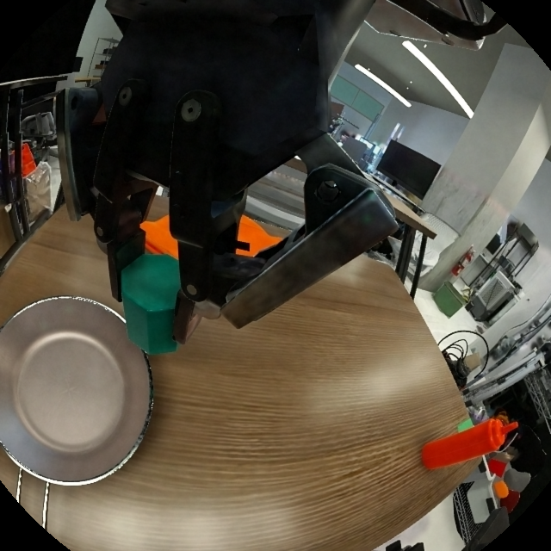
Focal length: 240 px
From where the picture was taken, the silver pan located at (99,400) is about 4.6 inches away.
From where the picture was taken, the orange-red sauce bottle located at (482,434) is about 4.9 inches away.
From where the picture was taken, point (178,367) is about 6.5 inches away.
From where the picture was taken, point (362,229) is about 1.9 inches away.
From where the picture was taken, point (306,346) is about 9.3 inches away.
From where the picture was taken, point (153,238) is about 8.9 inches away.
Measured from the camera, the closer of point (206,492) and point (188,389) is point (206,492).
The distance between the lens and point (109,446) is 3.7 inches.
